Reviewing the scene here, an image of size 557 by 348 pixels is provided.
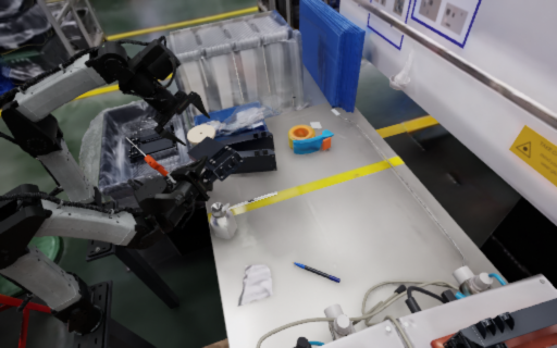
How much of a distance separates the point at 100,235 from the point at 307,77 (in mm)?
1172

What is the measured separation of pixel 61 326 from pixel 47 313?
12.4 cm

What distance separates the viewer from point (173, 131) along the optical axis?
1503mm

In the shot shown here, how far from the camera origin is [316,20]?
127.4 cm

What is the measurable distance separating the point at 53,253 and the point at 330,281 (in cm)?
167.0

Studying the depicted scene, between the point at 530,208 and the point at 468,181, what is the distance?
927 mm

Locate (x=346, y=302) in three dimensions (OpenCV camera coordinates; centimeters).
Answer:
(17.0, 32.1, 74.9)

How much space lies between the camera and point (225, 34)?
3.853 ft

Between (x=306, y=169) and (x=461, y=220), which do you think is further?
(x=461, y=220)

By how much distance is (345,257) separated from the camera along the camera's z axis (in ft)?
2.726

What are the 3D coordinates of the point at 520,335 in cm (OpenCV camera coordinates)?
(33.9, 22.6, 42.1)

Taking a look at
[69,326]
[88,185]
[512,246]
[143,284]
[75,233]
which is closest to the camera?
[75,233]

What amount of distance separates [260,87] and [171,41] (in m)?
0.376

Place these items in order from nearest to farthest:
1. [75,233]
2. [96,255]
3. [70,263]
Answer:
[75,233]
[96,255]
[70,263]

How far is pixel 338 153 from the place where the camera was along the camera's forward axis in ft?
3.624

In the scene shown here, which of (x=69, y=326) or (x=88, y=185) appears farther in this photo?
(x=88, y=185)

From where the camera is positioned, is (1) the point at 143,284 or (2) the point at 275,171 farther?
(1) the point at 143,284

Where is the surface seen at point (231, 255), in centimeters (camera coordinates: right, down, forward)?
(-13.6, 23.3, 86.5)

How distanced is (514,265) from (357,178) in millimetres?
673

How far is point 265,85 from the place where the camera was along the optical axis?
1218 millimetres

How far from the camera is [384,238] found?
859 mm

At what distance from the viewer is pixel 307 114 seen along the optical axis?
4.196 ft

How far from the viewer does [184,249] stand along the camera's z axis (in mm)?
1605
